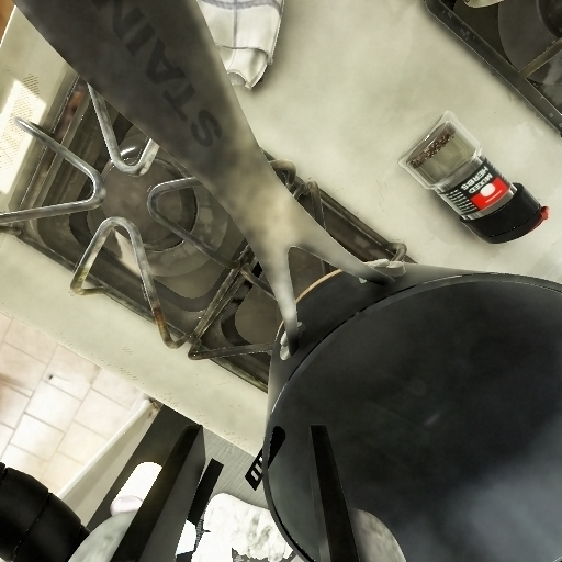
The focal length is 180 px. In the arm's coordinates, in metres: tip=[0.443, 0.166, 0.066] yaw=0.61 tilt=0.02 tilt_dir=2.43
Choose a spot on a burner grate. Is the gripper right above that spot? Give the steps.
Burner grate: at (255, 348)
Spot straight below the gripper: (272, 319)
Gap right in the picture ≈ -0.013 m
Gap up in the picture ≈ -0.007 m
Picture right, in the arm's axes = (cos(yaw), sin(yaw)) = (cos(0.61), sin(0.61)) = (0.820, 0.573)
Picture up, in the arm's axes = (-sin(yaw), cos(yaw)) = (-0.573, 0.820)
Move = gap right × picture right + gap up × picture up = -0.013 × (0.820, 0.573) + (-0.007) × (-0.573, 0.820) = (-0.007, -0.013) m
New position = tip + move = (0.443, 0.166) + (-0.007, -0.013) = (0.436, 0.153) m
Length of the move = √((-0.007)² + (-0.013)²) = 0.015 m
Lined up (within 0.02 m)? 0.015 < 0.02, so yes
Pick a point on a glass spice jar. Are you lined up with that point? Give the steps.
Glass spice jar: at (436, 161)
Spot straight below the gripper: (272, 319)
Gap right in the picture ≈ 0.133 m
Gap up in the picture ≈ 0.152 m
Picture right, in the arm's axes = (cos(yaw), sin(yaw)) = (cos(0.61), sin(0.61)) = (0.820, 0.573)
Picture up, in the arm's axes = (-sin(yaw), cos(yaw)) = (-0.573, 0.820)
Move = gap right × picture right + gap up × picture up = 0.133 × (0.820, 0.573) + 0.152 × (-0.573, 0.820) = (0.022, 0.201) m
New position = tip + move = (0.443, 0.166) + (0.022, 0.201) = (0.465, 0.367) m
Length of the move = √(0.022² + 0.201²) = 0.202 m
Lined up (within 0.02 m)? 0.202 ≥ 0.02, so no
